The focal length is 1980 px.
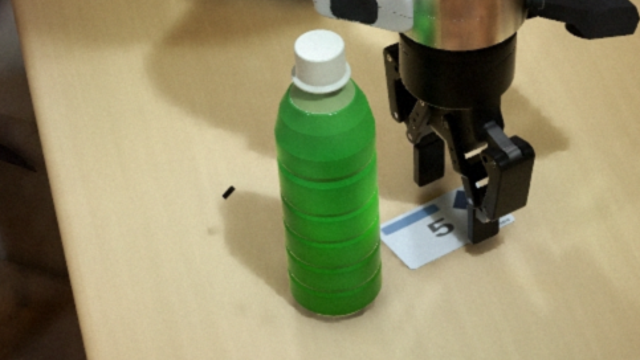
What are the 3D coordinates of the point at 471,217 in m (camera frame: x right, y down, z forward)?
(0.101, 0.025, 1.319)

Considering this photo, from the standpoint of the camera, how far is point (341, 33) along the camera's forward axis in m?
1.51

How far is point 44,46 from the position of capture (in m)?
1.52

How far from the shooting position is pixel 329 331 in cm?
129.4

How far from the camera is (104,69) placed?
1.50 metres

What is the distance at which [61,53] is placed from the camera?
4.974 feet

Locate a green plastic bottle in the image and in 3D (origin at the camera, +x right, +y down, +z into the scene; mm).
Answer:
[345, 217], at (16, 24, 1233)

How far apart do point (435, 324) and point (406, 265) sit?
0.189ft

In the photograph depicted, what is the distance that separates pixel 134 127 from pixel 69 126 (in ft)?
0.16

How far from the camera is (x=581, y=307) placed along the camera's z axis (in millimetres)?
1298

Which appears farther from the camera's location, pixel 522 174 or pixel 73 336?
pixel 73 336

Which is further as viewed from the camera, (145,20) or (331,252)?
(145,20)

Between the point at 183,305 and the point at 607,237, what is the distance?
0.952ft

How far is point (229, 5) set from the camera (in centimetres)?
154.8

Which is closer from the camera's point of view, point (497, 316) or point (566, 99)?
point (497, 316)

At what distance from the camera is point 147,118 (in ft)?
4.78

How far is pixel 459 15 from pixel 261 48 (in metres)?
0.34

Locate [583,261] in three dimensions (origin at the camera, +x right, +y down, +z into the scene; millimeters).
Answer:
(177, 55, 1328)
